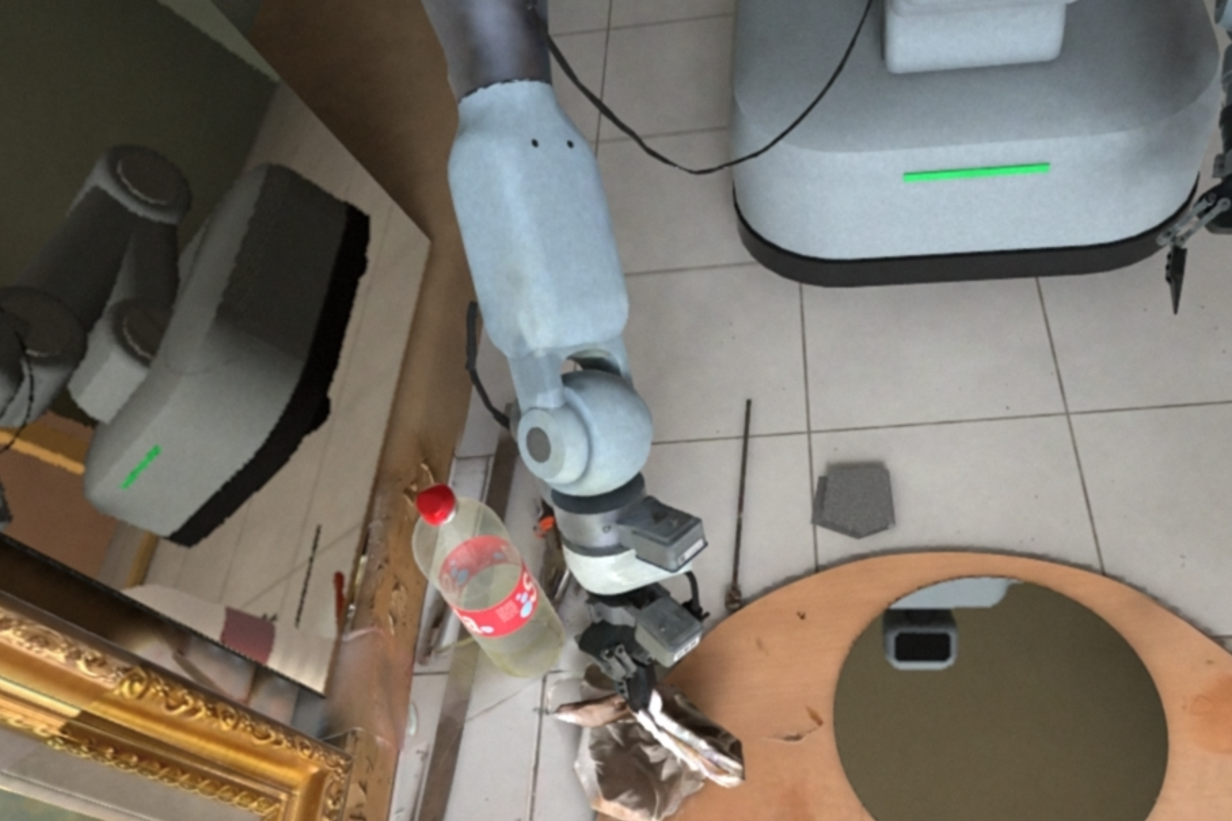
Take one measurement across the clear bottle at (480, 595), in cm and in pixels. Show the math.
Real size ≈ 8.1 cm
Edge pixels: (454, 611), (527, 567)
Size in the image = sqrt((527 - 454)^2 + (611 - 567)^2) = 85 px
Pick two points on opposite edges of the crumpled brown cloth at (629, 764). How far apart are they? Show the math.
Real size ≈ 14.9 cm
Edge pixels: (592, 808), (687, 697)
Size in the image = sqrt((687 - 592)^2 + (808 - 697)^2) = 146 px
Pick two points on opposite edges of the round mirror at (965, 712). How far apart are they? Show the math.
Real size ≈ 32.2 cm
Edge pixels: (848, 654), (1153, 807)
Size in the image = sqrt((1153 - 848)^2 + (807 - 654)^2) = 341 px
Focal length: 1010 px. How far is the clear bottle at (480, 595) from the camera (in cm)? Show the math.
Distance = focal length * real size / size in the image = 1010 * 8.1 / 85 = 96.2 cm
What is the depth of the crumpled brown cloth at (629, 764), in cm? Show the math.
Distance = focal length * real size / size in the image = 1010 * 14.9 / 146 = 103.1 cm
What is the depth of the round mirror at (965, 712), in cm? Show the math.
Distance = focal length * real size / size in the image = 1010 * 32.2 / 341 = 95.4 cm
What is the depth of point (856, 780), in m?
1.000
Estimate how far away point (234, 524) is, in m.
0.959
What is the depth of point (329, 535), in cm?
106.9
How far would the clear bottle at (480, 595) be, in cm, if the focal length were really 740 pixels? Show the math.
Distance = focal length * real size / size in the image = 740 * 8.1 / 85 = 70.5 cm
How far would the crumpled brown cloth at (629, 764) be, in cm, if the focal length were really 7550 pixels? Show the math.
Distance = focal length * real size / size in the image = 7550 * 14.9 / 146 = 770.5 cm
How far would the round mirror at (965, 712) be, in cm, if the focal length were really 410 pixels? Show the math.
Distance = focal length * real size / size in the image = 410 * 32.2 / 341 = 38.7 cm
